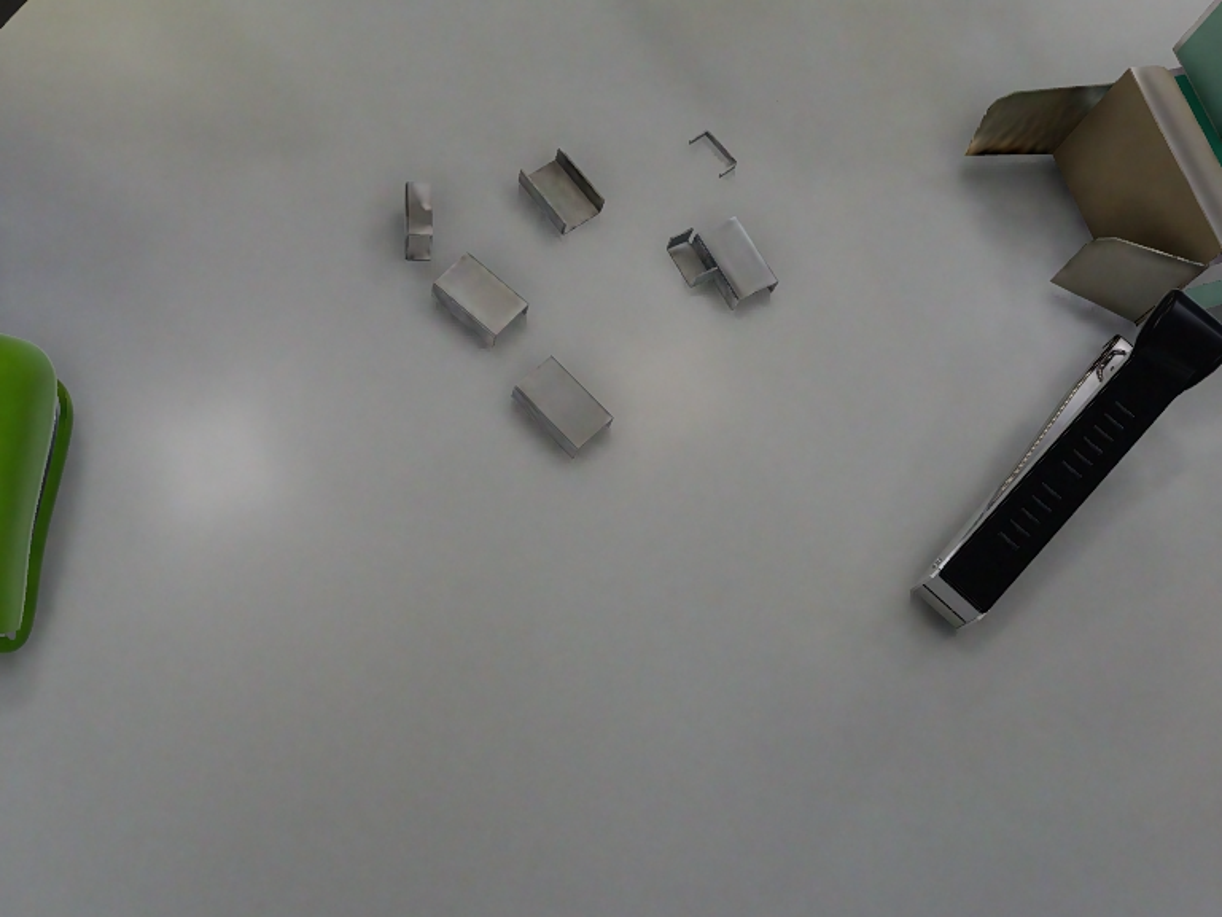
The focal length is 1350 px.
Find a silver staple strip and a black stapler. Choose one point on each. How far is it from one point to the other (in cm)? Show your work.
Silver staple strip: pixel (565, 193), depth ≈ 33.5 cm
Black stapler: pixel (1052, 470), depth ≈ 30.2 cm
Offset in the image plane ≈ 13.0 cm
Depth offset = 33.5 - 30.2 = 3.3 cm
Distance = sqrt(offset in the image plane^2 + depth offset^2) = sqrt(13.0^2 + 3.3^2) = 13.4 cm
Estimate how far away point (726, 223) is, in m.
0.33
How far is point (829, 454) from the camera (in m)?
0.32
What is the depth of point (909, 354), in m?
0.34
